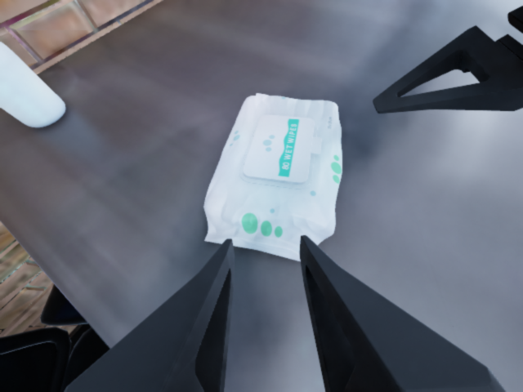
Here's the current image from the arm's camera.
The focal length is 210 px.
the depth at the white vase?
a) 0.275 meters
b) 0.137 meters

a) 0.275 meters

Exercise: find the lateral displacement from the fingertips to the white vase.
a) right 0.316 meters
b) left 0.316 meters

b) left 0.316 meters

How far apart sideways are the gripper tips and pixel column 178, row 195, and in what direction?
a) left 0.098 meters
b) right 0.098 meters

a) left 0.098 meters

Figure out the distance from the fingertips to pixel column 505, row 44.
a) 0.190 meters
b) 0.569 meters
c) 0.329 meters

a) 0.190 meters

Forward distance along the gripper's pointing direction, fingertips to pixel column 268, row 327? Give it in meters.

0.014 meters

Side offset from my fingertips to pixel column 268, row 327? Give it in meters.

Right 0.004 meters

